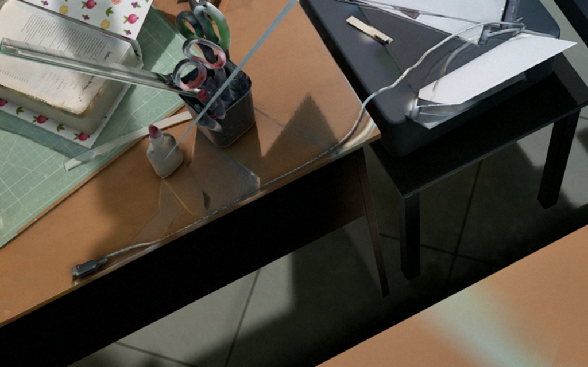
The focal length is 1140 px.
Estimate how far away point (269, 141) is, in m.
1.62
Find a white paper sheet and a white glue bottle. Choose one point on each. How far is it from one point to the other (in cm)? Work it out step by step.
White paper sheet: at (519, 50), depth ≈ 175.1 cm
White glue bottle: at (163, 170), depth ≈ 159.3 cm
Difference across the image ≈ 55.9 cm
Depth difference = 175.1 - 159.3 = 15.8 cm
Distance = √(difference across the image² + depth difference²) = √(55.9² + 15.8²) = 58.1 cm
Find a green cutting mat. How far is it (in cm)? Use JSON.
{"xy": [28, 190], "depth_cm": 162.3}
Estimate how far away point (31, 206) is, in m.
1.61
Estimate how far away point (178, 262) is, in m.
1.70
